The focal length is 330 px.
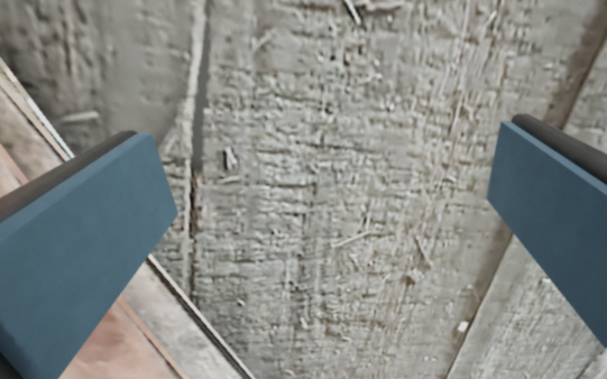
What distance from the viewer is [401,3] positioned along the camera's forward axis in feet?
0.483

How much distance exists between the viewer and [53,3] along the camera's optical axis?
5.30 inches

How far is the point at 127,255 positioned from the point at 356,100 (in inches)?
5.05

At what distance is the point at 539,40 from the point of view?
0.512 feet

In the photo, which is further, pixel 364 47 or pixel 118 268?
pixel 364 47

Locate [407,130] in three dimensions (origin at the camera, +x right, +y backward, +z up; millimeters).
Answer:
(58, -174, 32)

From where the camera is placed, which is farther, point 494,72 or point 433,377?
point 433,377

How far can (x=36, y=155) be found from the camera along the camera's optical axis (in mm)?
131

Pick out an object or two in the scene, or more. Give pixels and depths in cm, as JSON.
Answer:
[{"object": "wooden plank", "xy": [34, 105], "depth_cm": 14.0}]

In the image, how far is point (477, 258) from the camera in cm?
21.0

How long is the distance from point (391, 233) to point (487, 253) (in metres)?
0.072

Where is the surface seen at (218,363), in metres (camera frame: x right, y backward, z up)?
(-0.045, -0.190, -0.096)

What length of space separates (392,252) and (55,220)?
18.4 cm

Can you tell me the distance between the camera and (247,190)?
17.8 centimetres

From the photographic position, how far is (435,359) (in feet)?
0.811

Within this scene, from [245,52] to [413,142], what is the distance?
98mm

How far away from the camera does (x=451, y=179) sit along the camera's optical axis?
0.189m
